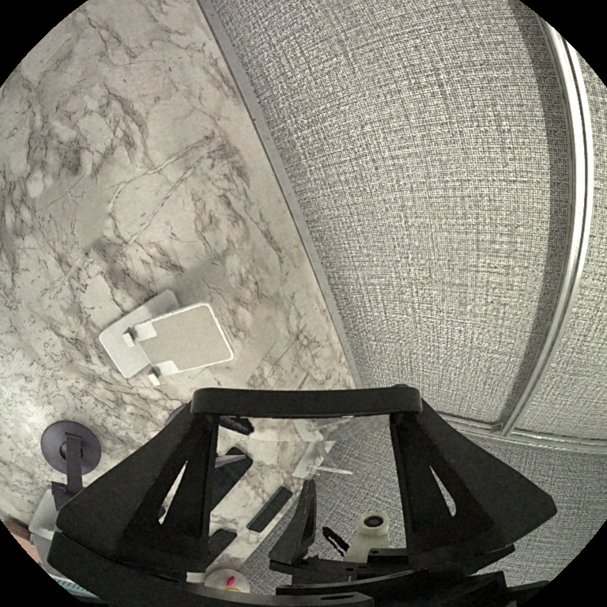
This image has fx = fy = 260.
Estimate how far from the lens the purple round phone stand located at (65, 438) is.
17.8cm
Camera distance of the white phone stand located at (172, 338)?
21.9cm
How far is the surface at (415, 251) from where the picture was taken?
41.5cm
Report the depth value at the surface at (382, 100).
27.5cm
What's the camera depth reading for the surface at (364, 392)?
6.4cm
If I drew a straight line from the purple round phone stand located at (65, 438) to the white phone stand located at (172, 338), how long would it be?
20.5cm
